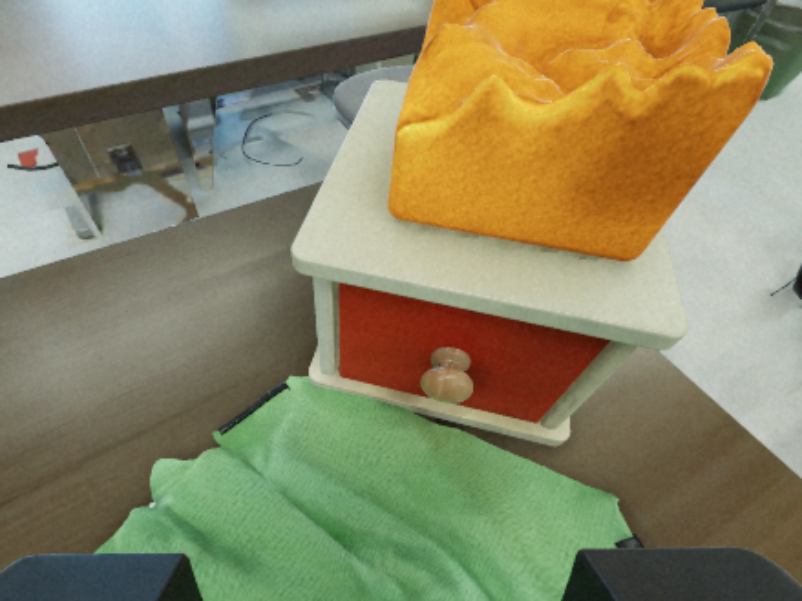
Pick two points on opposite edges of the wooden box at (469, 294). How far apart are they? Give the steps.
Real span: about 14.5 cm
Opposite edges: (310, 207), (611, 372)
Apparent span = sqrt((611 - 310)^2 + (372 - 207)^2) = 343 px
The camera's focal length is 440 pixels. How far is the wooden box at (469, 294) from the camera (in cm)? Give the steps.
Distance = focal length * real span / apparent span = 440 * 14.5 / 343 = 18.6 cm
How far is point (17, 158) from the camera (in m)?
1.505
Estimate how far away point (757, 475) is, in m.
0.235
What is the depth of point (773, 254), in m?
1.381
